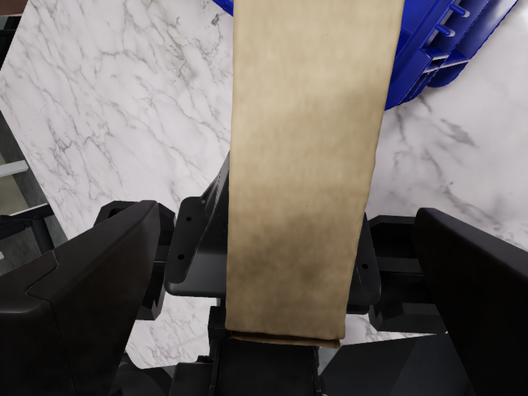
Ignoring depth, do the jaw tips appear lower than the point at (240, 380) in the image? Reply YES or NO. NO
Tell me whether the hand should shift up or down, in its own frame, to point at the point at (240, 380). down
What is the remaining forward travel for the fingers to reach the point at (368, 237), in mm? 69mm
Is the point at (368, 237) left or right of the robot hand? right
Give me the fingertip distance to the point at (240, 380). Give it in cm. 9.7cm
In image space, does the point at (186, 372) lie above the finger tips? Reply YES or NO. NO
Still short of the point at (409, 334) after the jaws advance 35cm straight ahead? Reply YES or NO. NO
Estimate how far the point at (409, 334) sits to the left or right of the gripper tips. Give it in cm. right 15.9cm
